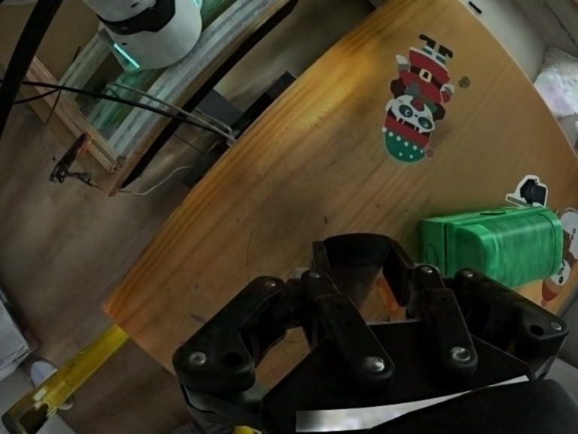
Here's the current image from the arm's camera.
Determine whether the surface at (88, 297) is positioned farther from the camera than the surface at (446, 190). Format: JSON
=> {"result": true}
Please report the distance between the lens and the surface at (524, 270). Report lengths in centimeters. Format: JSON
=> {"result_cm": 20.7}
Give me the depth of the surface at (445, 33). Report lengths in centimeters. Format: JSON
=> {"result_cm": 28.6}
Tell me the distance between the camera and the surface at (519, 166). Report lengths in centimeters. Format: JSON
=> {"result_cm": 30.1}
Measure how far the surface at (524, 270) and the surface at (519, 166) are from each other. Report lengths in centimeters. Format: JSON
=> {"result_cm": 16.9}
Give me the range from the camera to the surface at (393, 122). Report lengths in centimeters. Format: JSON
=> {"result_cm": 29.4}
